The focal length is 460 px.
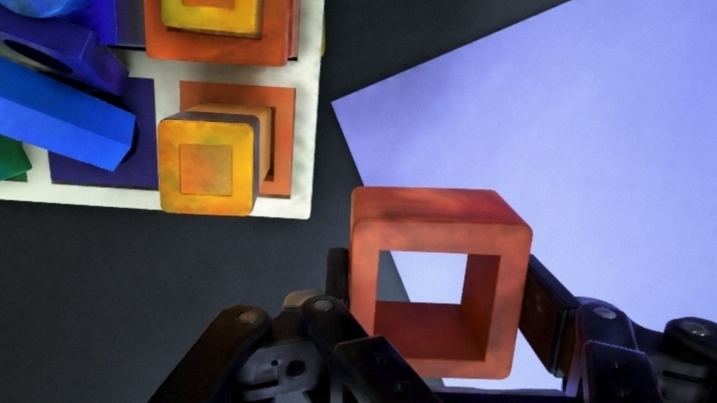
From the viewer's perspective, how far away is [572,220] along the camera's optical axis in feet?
0.863

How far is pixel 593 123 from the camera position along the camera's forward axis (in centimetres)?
24.8

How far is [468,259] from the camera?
181 mm

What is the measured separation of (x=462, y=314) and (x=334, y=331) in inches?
3.50

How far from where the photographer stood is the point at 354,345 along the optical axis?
0.310 ft

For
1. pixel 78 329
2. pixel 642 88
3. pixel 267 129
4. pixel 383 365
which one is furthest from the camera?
pixel 78 329

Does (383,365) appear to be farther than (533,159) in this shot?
No

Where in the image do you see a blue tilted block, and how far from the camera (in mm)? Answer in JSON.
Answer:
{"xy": [60, 109], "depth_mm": 187}

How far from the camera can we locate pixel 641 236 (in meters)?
0.268

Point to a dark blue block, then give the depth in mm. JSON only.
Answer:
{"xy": [40, 47], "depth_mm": 169}

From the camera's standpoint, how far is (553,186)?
0.842ft

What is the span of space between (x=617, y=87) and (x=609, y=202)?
0.199 feet

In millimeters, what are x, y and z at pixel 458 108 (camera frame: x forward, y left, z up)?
(241, -50, 47)

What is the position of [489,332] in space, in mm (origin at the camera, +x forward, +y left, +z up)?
(153, -42, -43)

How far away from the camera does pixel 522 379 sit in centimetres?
29.3

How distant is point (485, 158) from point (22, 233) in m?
0.261

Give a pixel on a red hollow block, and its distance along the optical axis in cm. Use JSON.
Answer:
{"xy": [483, 328], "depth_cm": 15.8}

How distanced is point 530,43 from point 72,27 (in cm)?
20.3

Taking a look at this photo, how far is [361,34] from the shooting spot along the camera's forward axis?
23.1 cm
